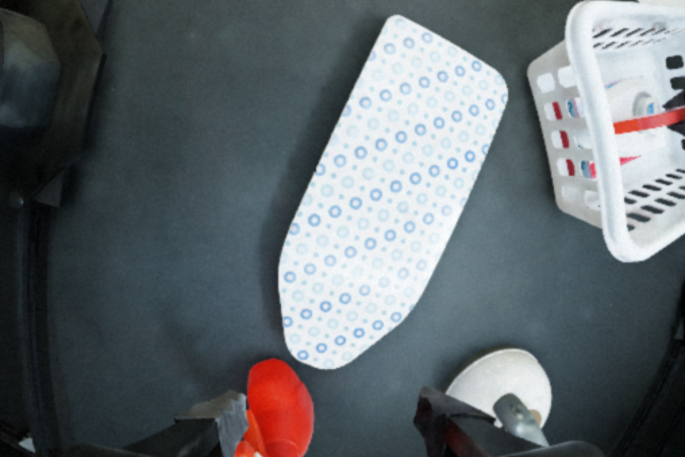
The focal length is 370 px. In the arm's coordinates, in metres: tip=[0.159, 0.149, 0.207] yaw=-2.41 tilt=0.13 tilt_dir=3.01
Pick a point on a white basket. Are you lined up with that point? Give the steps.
White basket: at (591, 64)
Spot straight below the gripper: (314, 281)
Gap right in the picture: about 0.177 m
Gap up in the picture: about 0.160 m
Picture right, in the arm's axes = (cos(yaw), sin(yaw)) = (cos(-2.41), sin(-2.41)) = (-0.744, -0.668)
Picture up, in the arm's axes = (-sin(yaw), cos(yaw)) = (0.668, -0.744)
Move = gap right * picture right + gap up * picture up = 0.177 * (-0.744, -0.668) + 0.160 * (0.668, -0.744) = (-0.025, -0.237) m
Target = tip + move = (0.159, 0.149) + (-0.025, -0.237) = (0.134, -0.088) m
Distance to move = sqrt((-0.025)^2 + (-0.237)^2) = 0.238 m
Lined up (within 0.02 m)? 0.238 >= 0.02, so no
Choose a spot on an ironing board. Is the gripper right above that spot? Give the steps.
Ironing board: at (391, 130)
Spot straight below the gripper: (314, 281)
Gap right in the picture: about 0.056 m
Gap up in the picture: about 0.111 m
Picture right, in the arm's axes = (cos(yaw), sin(yaw)) = (cos(-2.41), sin(-2.41)) = (-0.744, -0.668)
Picture up, in the arm's axes = (-sin(yaw), cos(yaw)) = (0.668, -0.744)
Move = gap right * picture right + gap up * picture up = 0.056 * (-0.744, -0.668) + 0.111 * (0.668, -0.744) = (0.032, -0.120) m
Target = tip + move = (0.159, 0.149) + (0.032, -0.120) = (0.191, 0.029) m
Distance to move = sqrt(0.032^2 + (-0.120)^2) = 0.124 m
Lined up (within 0.02 m)? 0.124 >= 0.02, so no
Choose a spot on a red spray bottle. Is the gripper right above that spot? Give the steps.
Red spray bottle: at (272, 409)
Spot straight below the gripper: (314, 281)
Gap right in the picture: about -0.035 m
Gap up in the picture: about -0.099 m
Picture right, in the arm's axes = (cos(yaw), sin(yaw)) = (cos(-2.41), sin(-2.41)) = (-0.744, -0.668)
Picture up, in the arm's axes = (-sin(yaw), cos(yaw)) = (0.668, -0.744)
Move = gap right * picture right + gap up * picture up = -0.035 * (-0.744, -0.668) + (-0.099) * (0.668, -0.744) = (-0.040, 0.097) m
Target = tip + move = (0.159, 0.149) + (-0.040, 0.097) = (0.119, 0.246) m
Distance to move = sqrt((-0.040)^2 + 0.097^2) = 0.105 m
Lined up (within 0.02 m)? 0.105 >= 0.02, so no
